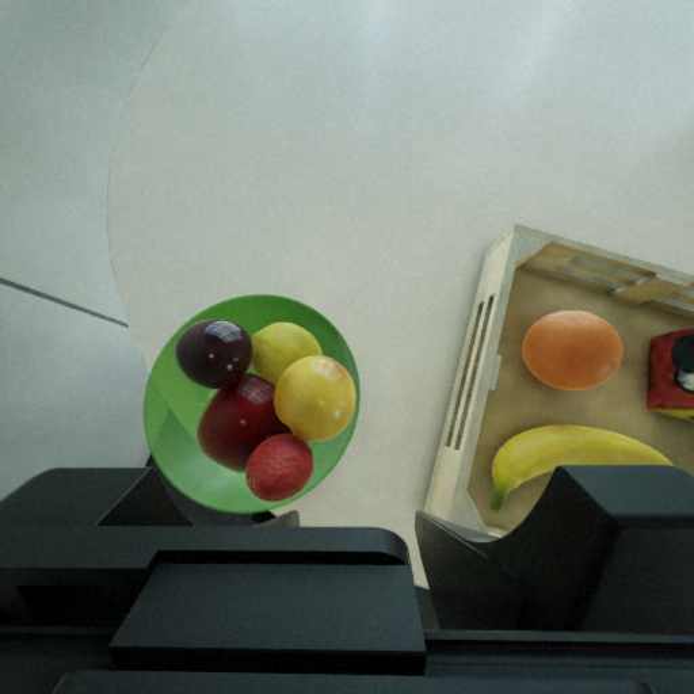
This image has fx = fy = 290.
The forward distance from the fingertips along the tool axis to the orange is 11.8 centimetres.
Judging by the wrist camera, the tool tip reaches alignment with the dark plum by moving up.
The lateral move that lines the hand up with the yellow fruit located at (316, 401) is 2.6 centimetres left.
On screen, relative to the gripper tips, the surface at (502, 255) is higher.
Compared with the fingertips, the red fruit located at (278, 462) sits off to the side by 4.8 centimetres left.
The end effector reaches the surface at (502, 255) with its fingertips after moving 13.9 centimetres right, 11.3 centimetres up and 19.2 centimetres forward.
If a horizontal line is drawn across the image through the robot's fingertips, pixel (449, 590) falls below it.
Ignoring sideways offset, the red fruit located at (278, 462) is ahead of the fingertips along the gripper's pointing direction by 3.8 centimetres.
